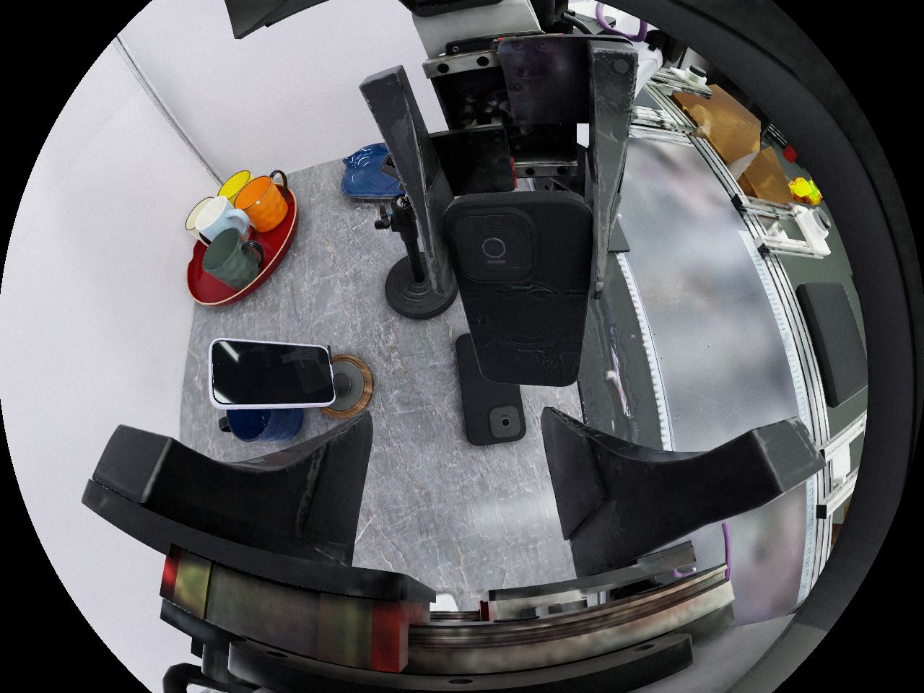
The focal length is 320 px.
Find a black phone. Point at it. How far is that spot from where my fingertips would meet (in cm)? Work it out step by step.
Where the fingertips would meet: at (454, 408), depth ≈ 14.2 cm
Black phone: at (537, 334), depth ≈ 19.8 cm
Ahead = object depth - fingertip depth = 19.8 - 14.2 = 5.6 cm
Right of the fingertips ≈ 5.1 cm
Down from the fingertips ≈ -3.5 cm
Distance = sqrt(ahead^2 + right^2 + down^2) = sqrt(5.6^2 + 5.1^2 + (-3.5)^2) = 8.3 cm
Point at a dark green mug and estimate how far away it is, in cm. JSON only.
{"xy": [234, 268], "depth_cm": 44.1}
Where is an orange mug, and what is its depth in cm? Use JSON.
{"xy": [259, 190], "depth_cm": 51.4}
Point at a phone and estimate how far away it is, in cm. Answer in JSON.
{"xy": [278, 376], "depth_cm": 30.9}
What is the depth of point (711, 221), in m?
0.49
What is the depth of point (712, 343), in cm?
41.3
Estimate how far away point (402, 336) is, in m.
0.45
